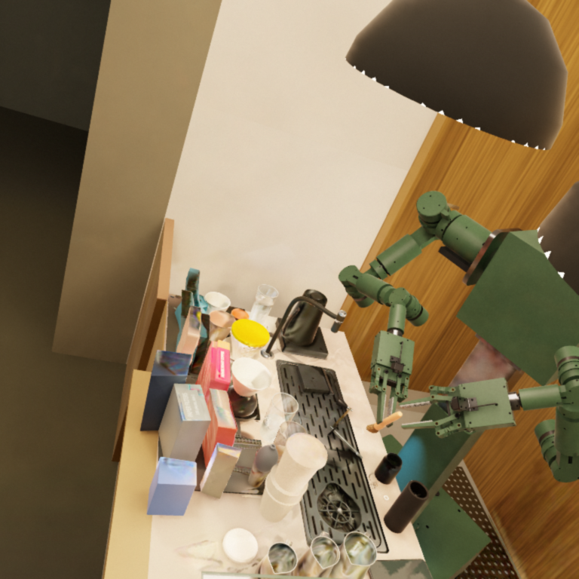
Q1. Please give distance of point <305, 346> from the filter box at pixel <189, 418>. Round it. Don't use digits.
A1. Sixty-four centimetres.

Q2. For this image, determine the depth of point <515, 247>. Round it. Don't use digits.
A2. One hundred forty-one centimetres.

Q3. For this image, determine the depth of the small slim package at pixel <228, 454>. Round it. Don't use digits.
A3. One hundred nine centimetres.

Q4. Relative to the camera, is point <420, 194> nearer than the yellow-lidded container at pixel <246, 337>?
A4. No.

